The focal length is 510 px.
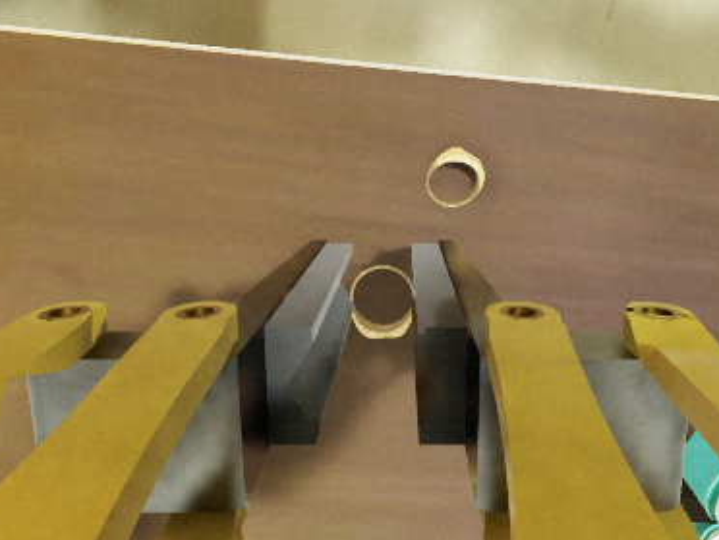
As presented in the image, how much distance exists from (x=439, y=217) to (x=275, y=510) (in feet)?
0.491

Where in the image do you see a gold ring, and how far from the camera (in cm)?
(476,167), 16.9 cm

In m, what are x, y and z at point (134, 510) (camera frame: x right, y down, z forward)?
(-0.016, 0.017, 0.040)

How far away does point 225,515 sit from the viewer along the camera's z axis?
0.245 feet

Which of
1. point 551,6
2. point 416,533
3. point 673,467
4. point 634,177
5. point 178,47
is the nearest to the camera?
point 673,467

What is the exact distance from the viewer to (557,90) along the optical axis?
0.167 metres

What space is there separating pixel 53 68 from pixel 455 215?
13.8 cm

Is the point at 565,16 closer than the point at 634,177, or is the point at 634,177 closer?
the point at 634,177

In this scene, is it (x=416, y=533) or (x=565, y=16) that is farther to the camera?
(x=565, y=16)

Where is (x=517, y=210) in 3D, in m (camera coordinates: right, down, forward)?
(0.059, -0.023, 0.185)

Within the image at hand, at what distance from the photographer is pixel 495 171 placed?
7.03 inches

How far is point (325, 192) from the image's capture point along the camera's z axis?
0.591 feet

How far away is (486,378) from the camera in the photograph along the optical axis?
6.7 cm

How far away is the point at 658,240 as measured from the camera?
191 millimetres

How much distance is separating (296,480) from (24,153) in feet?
0.534

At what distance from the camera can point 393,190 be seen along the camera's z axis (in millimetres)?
181

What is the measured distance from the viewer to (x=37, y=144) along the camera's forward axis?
172 mm

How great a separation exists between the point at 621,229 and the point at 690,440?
0.114 m
